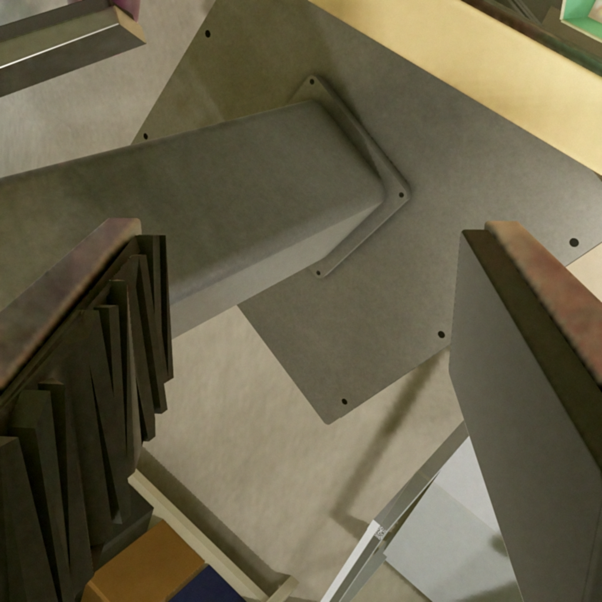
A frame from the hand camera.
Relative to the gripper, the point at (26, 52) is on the left.
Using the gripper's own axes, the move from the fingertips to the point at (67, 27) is 0.052 m left, 0.028 m up and 0.076 m forward.
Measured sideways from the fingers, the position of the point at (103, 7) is 0.044 m left.
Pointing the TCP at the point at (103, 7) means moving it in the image up.
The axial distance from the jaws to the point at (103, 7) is 0.077 m.
